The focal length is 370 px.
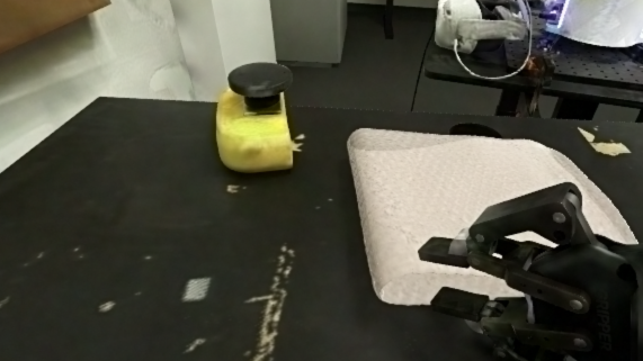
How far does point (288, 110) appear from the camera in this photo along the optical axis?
1.777 feet

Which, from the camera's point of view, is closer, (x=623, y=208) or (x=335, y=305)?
(x=335, y=305)

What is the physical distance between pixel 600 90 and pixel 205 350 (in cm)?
66.9

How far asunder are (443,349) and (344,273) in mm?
98

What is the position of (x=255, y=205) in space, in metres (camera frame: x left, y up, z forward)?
(0.059, -0.024, 0.386)

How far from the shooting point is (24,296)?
0.32m

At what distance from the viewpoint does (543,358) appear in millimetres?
224

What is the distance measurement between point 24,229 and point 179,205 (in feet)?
0.40

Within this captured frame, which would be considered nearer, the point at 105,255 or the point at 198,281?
the point at 198,281

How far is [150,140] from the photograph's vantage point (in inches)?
19.26

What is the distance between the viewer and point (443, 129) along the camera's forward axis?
1.608 ft

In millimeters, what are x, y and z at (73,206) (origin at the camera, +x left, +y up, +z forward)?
(225, -24, 398)

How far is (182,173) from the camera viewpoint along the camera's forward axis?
433 millimetres

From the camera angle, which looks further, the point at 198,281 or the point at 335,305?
the point at 198,281

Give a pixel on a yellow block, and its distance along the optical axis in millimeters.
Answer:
(261, 83), 414 millimeters

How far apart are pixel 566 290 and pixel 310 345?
0.563 ft

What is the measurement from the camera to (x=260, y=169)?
0.42 m

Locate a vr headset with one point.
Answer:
(478, 20)

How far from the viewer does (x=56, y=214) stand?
15.37 inches
